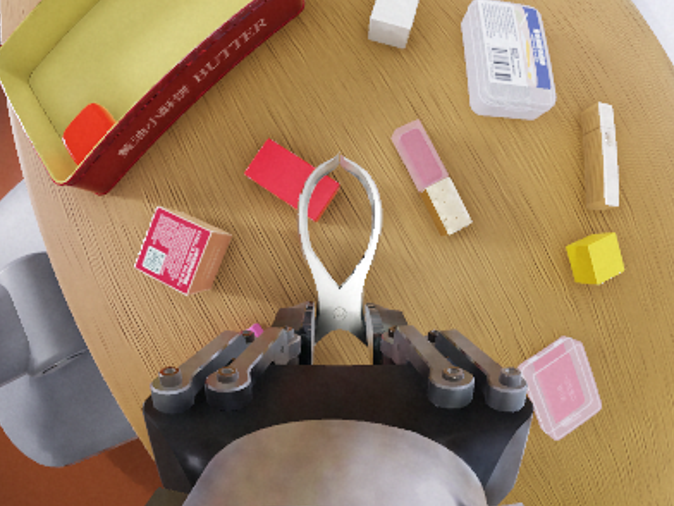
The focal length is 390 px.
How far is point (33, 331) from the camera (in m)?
0.500
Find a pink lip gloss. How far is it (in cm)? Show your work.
Pixel: (439, 205)
Endpoints: (403, 125), (457, 230)
Size in the image = √((457 - 403)² + (230 - 125)²) = 118 px
True size ≈ 8.0 cm
Depth = focal length · true size / size in the image = 390 · 8.0 / 118 = 26.4 cm
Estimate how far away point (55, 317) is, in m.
0.533
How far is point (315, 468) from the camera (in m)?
0.042
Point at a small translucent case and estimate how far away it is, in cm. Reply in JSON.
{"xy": [564, 360], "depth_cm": 24.8}
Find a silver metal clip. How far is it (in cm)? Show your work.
Pixel: (332, 300)
Endpoints: (301, 249), (377, 249)
Size in the image = 377 - 301 = 76 px
True size ≈ 3.6 cm
Depth = focal length · true size / size in the image = 390 · 3.6 / 76 = 18.5 cm
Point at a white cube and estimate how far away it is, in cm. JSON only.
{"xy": [389, 6], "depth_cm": 25.6}
